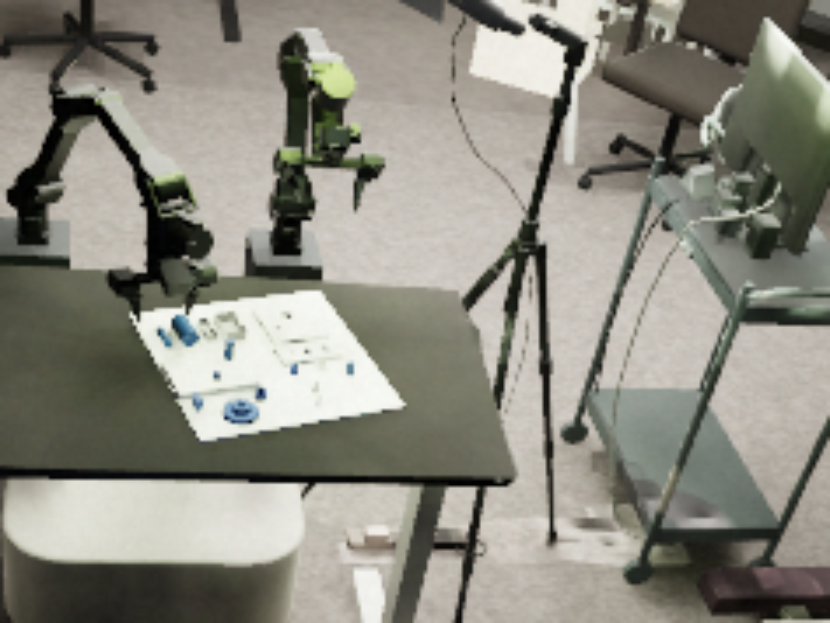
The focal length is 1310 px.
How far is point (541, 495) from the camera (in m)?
3.581
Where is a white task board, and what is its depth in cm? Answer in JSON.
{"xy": [313, 330], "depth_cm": 244.0}
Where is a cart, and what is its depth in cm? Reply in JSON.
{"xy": [705, 484], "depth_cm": 340.7}
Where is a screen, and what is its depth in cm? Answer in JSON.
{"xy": [786, 141], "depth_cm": 293.1}
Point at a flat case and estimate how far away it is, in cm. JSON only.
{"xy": [751, 586], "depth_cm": 332.9}
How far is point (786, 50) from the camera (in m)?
2.943
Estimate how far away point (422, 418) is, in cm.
231.1
